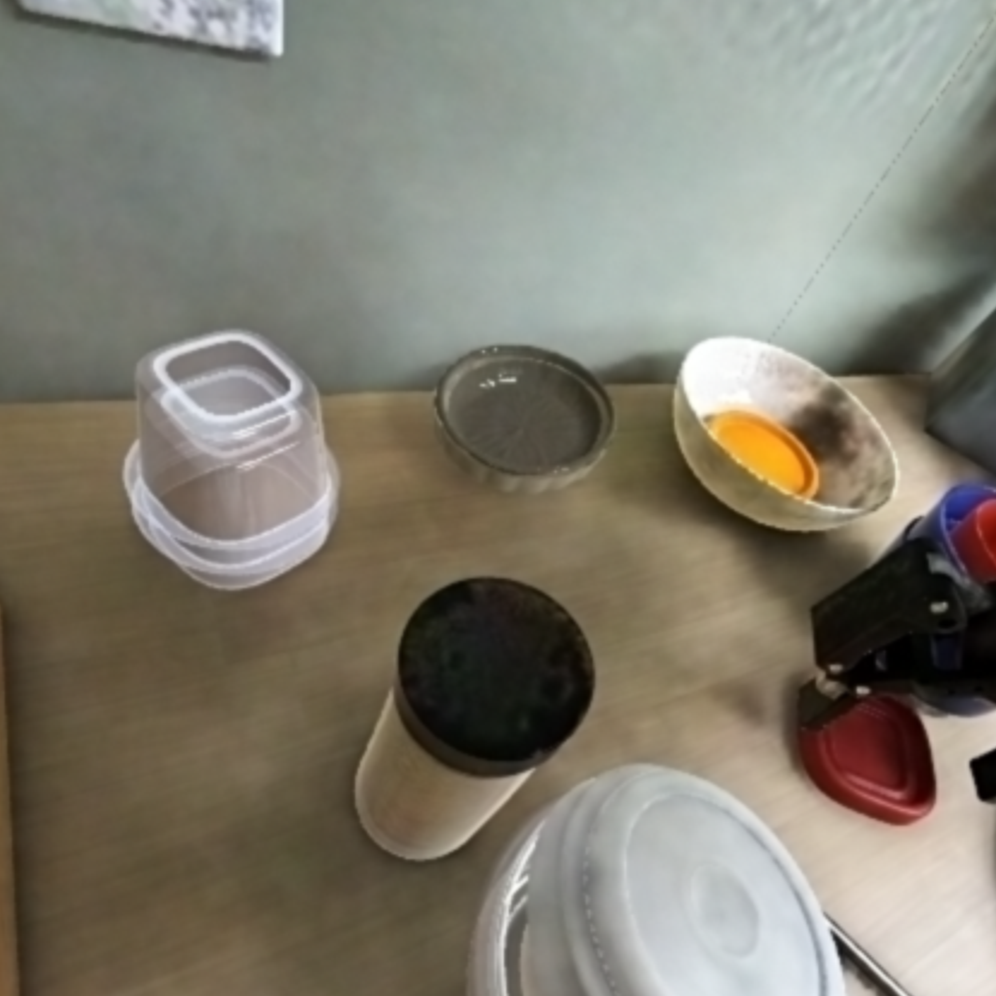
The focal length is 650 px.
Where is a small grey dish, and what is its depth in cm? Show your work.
Pixel: (553, 421)
Edge pixels: (434, 407), (614, 430)
Apparent span = √((614 − 434)² + (430 − 407)²) = 181 px
Real span ≈ 9.9 cm
Depth = focal length × real span ÷ apparent span = 650 × 9.9 ÷ 181 = 35.6 cm
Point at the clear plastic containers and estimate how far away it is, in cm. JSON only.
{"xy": [200, 430], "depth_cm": 20.1}
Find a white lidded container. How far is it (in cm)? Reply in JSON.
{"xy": [666, 973], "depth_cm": 14.4}
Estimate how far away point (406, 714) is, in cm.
15.0
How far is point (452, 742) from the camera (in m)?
0.144
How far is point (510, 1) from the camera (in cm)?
23.6
